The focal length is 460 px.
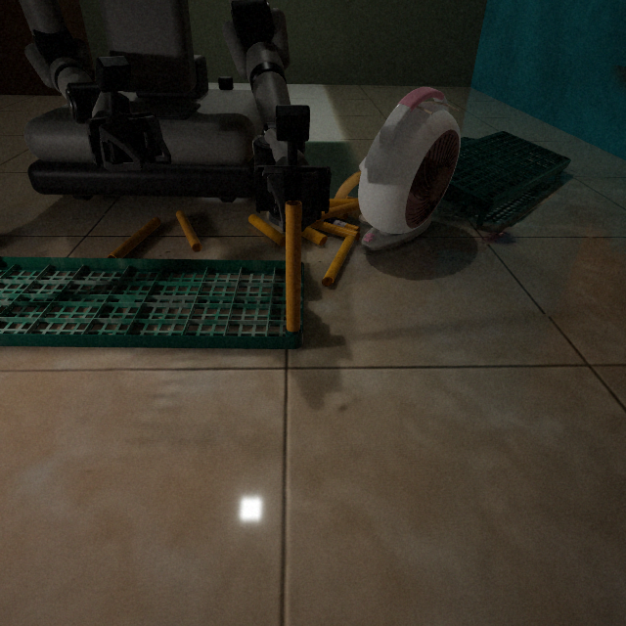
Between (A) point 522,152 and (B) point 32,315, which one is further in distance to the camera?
(A) point 522,152

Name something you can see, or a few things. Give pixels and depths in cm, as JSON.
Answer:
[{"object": "green grid shelf", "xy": [519, 143], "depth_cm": 134.8}, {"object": "yellow tube", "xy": [290, 229], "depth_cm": 54.5}]

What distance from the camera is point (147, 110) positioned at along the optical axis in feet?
3.19

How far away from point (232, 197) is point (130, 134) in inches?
12.31

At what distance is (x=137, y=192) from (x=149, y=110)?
0.18 m

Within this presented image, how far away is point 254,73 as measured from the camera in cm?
79.4

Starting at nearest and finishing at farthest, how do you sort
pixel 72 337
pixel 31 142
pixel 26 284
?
1. pixel 72 337
2. pixel 26 284
3. pixel 31 142

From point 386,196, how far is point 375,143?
0.09 metres

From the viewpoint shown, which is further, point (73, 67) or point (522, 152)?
point (522, 152)

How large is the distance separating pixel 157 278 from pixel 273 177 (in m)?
0.32

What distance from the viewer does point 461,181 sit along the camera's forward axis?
1035mm

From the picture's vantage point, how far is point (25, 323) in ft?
2.21

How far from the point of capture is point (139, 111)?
37.83 inches

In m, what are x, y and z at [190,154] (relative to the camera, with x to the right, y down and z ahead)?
(-0.252, -0.326, 0.934)

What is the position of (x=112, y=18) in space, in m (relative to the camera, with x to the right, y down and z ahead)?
(-0.412, -0.607, 0.937)

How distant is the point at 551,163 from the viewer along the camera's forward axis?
126.4 centimetres

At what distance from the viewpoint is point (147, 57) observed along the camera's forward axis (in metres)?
0.98

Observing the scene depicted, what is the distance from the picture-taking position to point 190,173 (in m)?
0.95
